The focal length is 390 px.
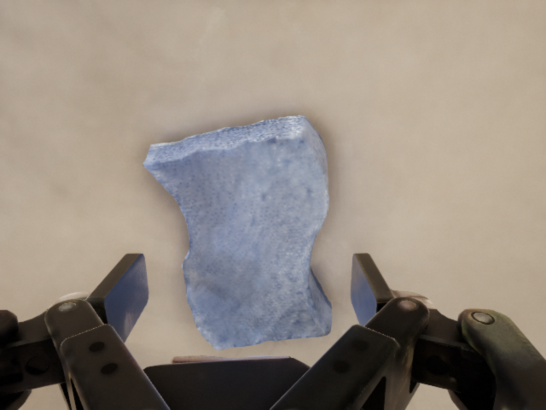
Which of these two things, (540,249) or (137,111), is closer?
(137,111)

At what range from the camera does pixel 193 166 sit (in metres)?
0.146

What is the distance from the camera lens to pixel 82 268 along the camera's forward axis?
0.643ft

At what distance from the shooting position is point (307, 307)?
0.598 ft

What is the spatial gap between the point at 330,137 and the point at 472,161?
6.4 centimetres

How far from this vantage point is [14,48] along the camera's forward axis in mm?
142

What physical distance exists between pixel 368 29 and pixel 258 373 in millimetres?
122

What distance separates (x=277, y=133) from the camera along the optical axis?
0.143m

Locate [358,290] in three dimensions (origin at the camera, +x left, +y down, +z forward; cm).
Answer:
(-3.2, 3.2, 14.4)

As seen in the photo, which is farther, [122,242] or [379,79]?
[122,242]

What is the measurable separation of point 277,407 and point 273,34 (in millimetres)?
122

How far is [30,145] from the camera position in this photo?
0.531 feet

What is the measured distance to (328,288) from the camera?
20.6 centimetres

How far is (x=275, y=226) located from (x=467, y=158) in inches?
3.51

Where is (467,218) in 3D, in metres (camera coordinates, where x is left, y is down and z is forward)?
(-0.093, 0.006, 0.185)

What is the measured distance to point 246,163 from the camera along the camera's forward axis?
0.147 m

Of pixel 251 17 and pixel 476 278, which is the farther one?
pixel 476 278
